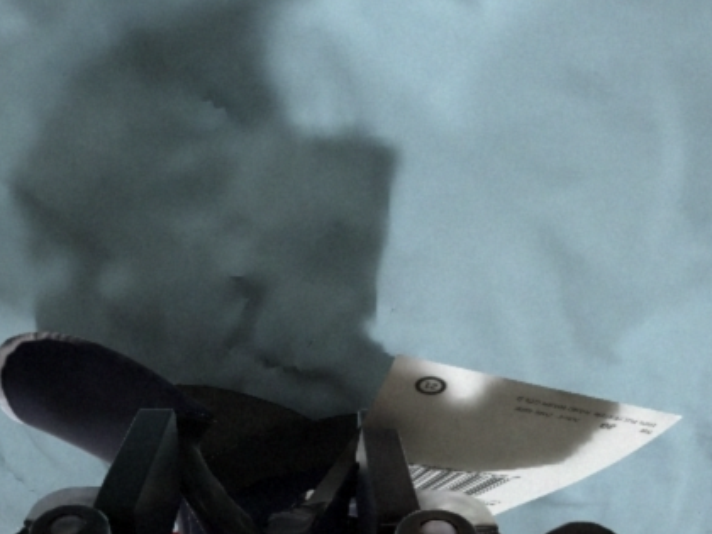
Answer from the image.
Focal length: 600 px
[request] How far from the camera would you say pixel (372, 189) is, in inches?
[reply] 11.6 in
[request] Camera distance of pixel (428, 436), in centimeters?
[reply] 10.9 cm
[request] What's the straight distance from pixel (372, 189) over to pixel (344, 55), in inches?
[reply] 2.7 in
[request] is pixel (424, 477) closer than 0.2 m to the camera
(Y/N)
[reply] Y
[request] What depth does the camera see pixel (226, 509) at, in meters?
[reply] 0.124 m
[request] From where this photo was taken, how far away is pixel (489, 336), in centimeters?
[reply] 32.9 cm
